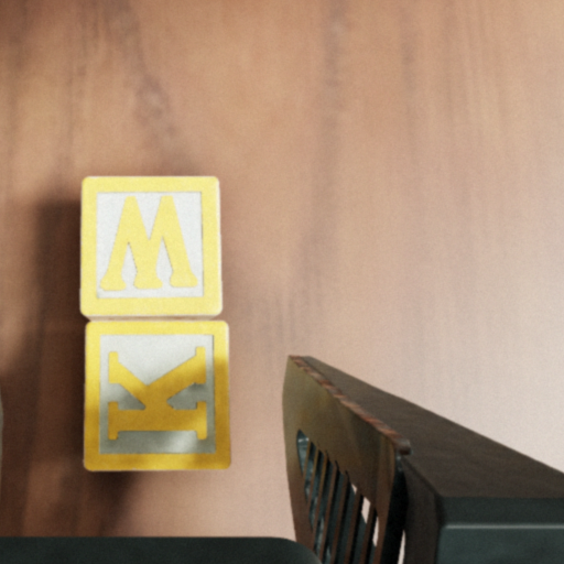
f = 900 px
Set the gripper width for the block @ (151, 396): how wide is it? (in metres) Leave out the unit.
0.030
